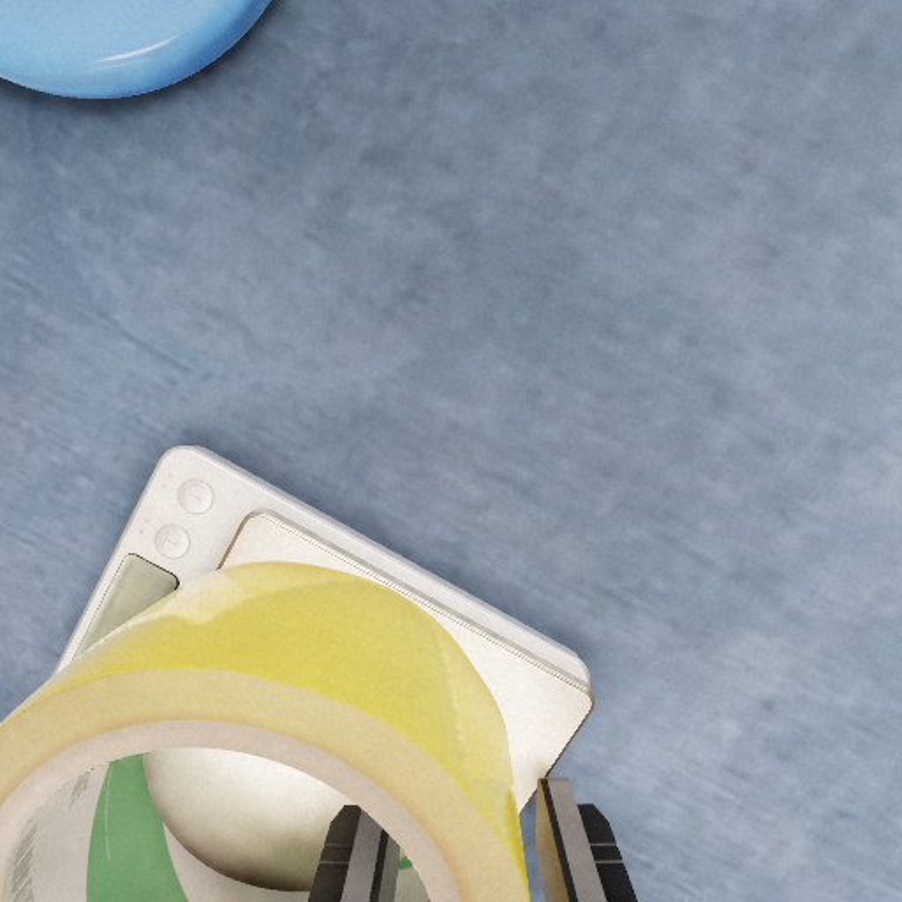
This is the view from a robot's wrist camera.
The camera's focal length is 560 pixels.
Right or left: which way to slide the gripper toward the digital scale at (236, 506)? left
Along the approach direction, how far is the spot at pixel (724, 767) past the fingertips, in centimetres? 3.6
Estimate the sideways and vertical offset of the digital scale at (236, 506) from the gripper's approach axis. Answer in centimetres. left 5.8, up 6.9
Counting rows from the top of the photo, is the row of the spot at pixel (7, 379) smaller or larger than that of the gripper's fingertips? smaller
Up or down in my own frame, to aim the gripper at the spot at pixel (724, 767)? down
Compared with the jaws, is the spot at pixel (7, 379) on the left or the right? left
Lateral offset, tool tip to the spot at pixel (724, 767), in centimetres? right 7.6
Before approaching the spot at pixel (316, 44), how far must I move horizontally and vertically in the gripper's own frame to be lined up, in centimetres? left 3.6, up 17.9
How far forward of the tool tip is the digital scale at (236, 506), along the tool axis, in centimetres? 2.6
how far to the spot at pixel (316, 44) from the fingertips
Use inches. 7.3
